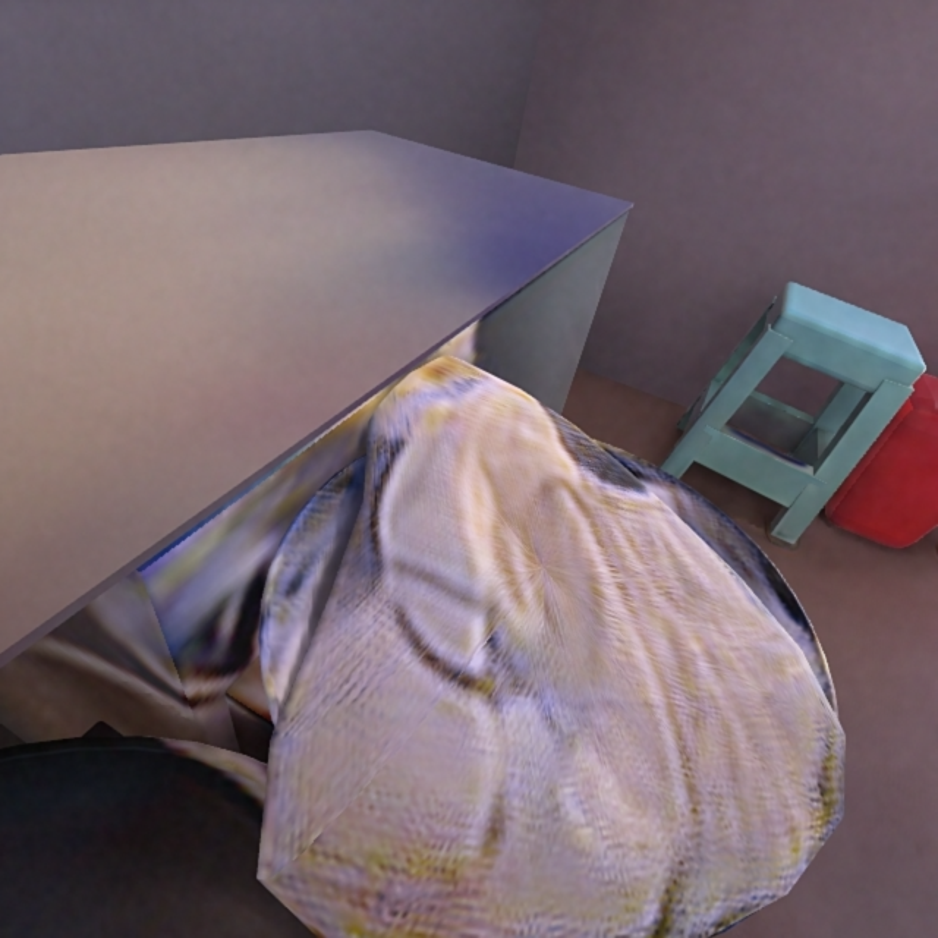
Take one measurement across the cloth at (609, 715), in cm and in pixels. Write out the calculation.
Actual size ≈ 20.2 cm
Opposite edges: (316, 625), (843, 787)
Size in pixels = √((843 − 316)² + (787 − 625)²) = 551 px
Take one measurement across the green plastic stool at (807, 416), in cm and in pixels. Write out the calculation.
Actual size ≈ 40.6 cm
Opposite edges: (728, 355), (861, 458)
Size in pixels = √((861 − 728)² + (458 − 355)²) = 168 px
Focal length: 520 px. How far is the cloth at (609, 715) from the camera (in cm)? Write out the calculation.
Distance = focal length × actual size ÷ size in pixels = 520 × 20.2 ÷ 551 = 19.1 cm
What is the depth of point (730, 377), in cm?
115.7
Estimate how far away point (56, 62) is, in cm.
49.3
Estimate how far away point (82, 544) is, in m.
0.18
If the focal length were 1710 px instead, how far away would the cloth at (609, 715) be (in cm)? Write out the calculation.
Distance = focal length × actual size ÷ size in pixels = 1710 × 20.2 ÷ 551 = 62.7 cm
